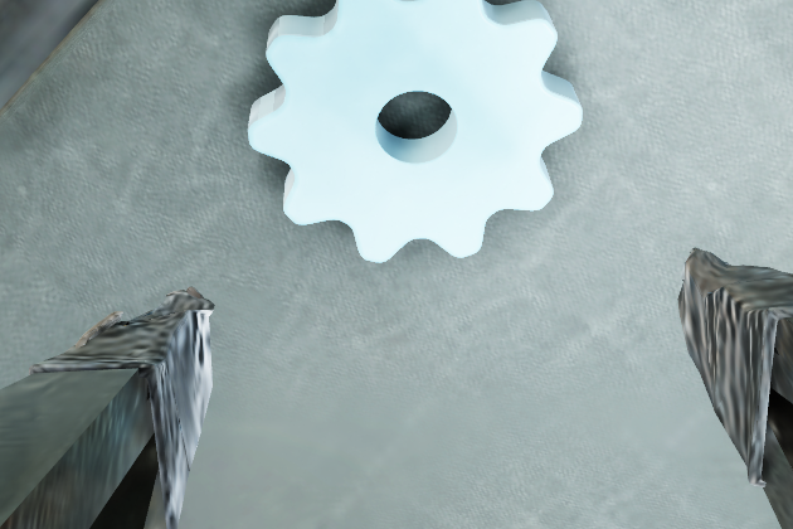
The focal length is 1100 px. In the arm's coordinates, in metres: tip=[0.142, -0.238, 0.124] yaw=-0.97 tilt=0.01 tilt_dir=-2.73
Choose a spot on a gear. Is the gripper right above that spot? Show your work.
Gear: pixel (341, 131)
Going straight down, the gripper lands at: (428, 167)
Error right in the picture ≈ -0.014 m
Error up in the picture ≈ 0.007 m
Picture right, in the arm's axes = (cos(yaw), sin(yaw)) = (cos(-0.97), sin(-0.97)) = (0.565, -0.825)
Picture up, in the arm's axes = (-sin(yaw), cos(yaw)) = (0.825, 0.565)
Move = error right · picture right + error up · picture up = -0.014 · (0.565, -0.825) + 0.007 · (0.825, 0.565) = (-0.002, 0.016) m
New position = tip + move = (0.142, -0.238) + (-0.002, 0.016) = (0.140, -0.222) m
Distance to move = √((-0.002)² + 0.016²) = 0.016 m
Lined up (within 0.02 m)? 0.016 < 0.02, so yes
